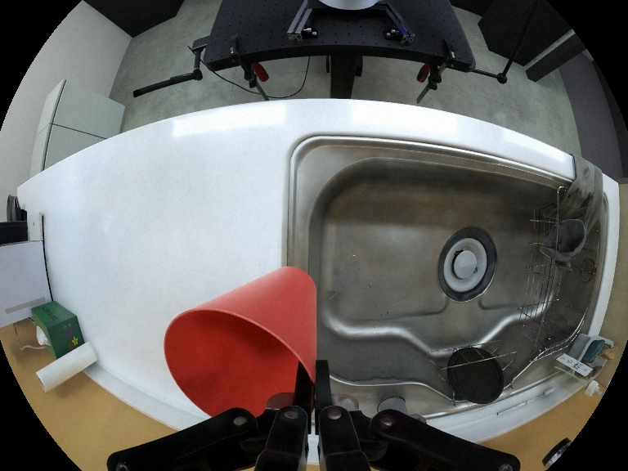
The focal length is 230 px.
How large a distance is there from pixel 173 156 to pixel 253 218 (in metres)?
0.180

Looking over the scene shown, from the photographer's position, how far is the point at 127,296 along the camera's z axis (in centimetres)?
34.0

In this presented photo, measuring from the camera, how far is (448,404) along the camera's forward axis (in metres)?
0.316

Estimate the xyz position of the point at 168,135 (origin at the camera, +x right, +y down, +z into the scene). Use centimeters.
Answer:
(-24.7, -17.0, 30.6)

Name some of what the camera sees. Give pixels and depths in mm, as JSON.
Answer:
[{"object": "white paper roll", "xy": [87, 358], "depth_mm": 336}, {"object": "sink drain cover", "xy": [461, 273], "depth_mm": 498}, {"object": "grey cloth", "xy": [569, 205], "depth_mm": 280}]

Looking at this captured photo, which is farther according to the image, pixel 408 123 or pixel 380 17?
pixel 380 17

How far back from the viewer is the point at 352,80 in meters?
0.597

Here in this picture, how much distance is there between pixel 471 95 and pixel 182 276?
1679 mm

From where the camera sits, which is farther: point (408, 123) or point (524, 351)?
point (524, 351)

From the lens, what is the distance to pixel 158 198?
315mm

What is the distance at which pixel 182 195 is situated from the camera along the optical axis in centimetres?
31.0

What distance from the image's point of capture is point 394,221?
0.477 meters

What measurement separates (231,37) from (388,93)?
0.961 m

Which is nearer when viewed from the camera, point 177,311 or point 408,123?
point 408,123

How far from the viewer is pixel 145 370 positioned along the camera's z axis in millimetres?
355

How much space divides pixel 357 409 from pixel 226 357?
4.62 inches

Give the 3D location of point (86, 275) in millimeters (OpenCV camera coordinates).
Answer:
(-560, 99, 354)

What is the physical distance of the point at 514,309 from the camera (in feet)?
1.510
